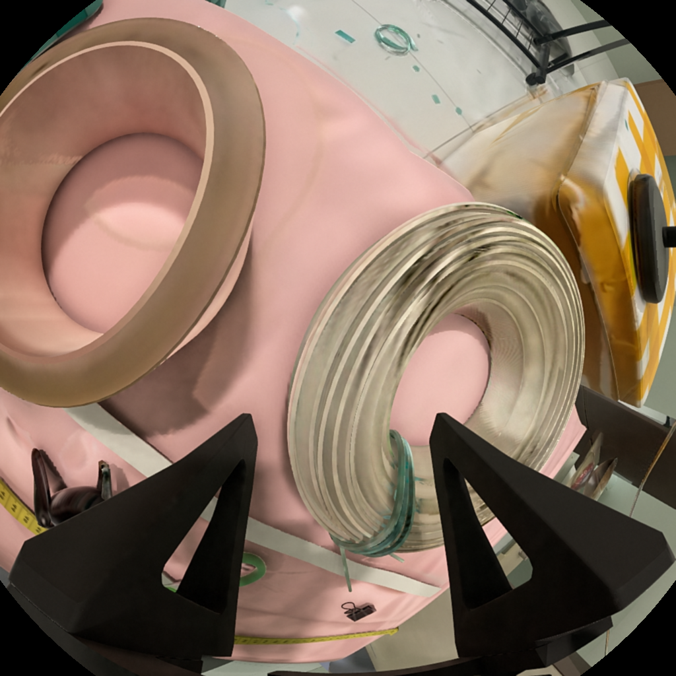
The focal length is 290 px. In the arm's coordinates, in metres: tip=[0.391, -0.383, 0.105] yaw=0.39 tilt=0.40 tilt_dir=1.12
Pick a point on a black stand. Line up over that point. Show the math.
Black stand: pixel (650, 250)
Where the gripper would land: (324, 400)
Offset right in the picture ≈ 0.202 m
Offset up in the picture ≈ 0.082 m
Picture right, in the arm's axes = (cos(yaw), sin(yaw)) = (cos(0.39), sin(0.39)) = (0.925, 0.380)
Picture up, in the arm's axes = (-sin(yaw), cos(yaw)) = (-0.380, 0.925)
Move = offset right × picture right + offset up × picture up = 0.202 × (0.925, 0.380) + 0.082 × (-0.380, 0.925) = (0.156, 0.153) m
New position = tip + move = (0.391, -0.383) + (0.156, 0.153) = (0.547, -0.230) m
Length of the move = √(0.156² + 0.153²) = 0.219 m
Lined up before the move (within 0.02 m)? 0.219 ≥ 0.02, so no
